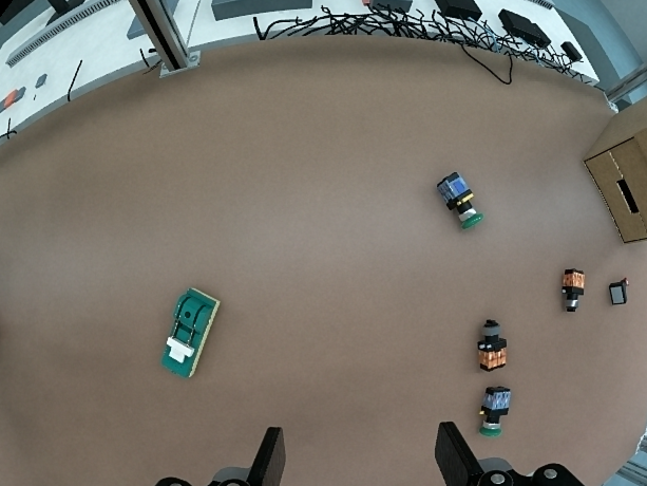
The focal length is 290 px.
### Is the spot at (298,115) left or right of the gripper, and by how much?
3.2 inches left, approximately.

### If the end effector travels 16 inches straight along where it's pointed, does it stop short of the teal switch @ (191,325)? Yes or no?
no

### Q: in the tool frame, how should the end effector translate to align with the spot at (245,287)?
Jog 5.7 inches left and 1.2 inches up.

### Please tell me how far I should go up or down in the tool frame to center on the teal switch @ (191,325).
Move the gripper 0.6 inches down.

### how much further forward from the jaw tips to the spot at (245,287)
10.5 inches or so.

